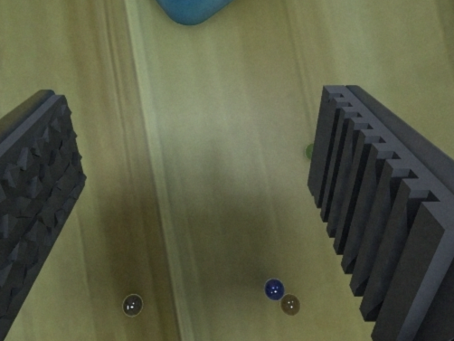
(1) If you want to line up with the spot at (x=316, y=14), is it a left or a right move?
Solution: right
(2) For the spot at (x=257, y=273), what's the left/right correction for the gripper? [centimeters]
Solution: 3.9 centimeters right
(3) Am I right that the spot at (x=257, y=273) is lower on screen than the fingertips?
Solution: yes
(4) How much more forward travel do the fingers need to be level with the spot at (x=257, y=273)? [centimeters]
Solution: 10.5 centimeters
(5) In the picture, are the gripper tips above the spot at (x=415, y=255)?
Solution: yes
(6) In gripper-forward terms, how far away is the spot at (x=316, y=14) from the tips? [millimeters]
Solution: 214 millimeters
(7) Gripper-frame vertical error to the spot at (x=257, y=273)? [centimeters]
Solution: 17.5 centimeters down
